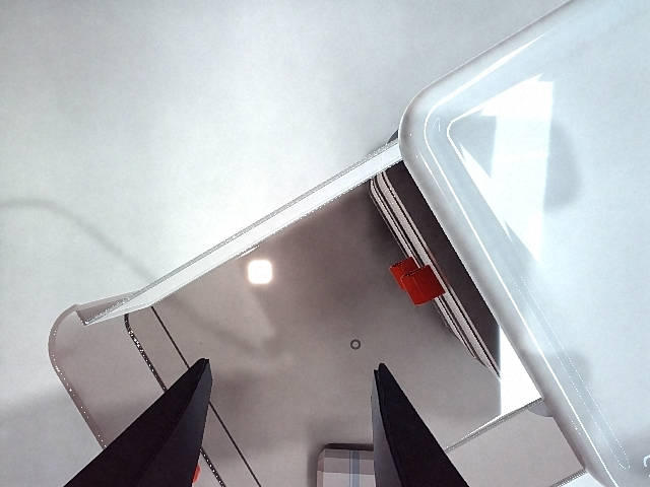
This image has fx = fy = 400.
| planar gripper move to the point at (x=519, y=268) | right by 0.06 m; up by 0.03 m |
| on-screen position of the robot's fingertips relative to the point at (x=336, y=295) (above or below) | below |
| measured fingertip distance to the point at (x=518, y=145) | 0.09 m |
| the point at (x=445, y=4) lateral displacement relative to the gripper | right by 0.08 m |
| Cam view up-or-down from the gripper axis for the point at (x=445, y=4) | up |
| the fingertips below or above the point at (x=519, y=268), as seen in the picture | below |
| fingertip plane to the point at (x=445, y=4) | 0.22 m |
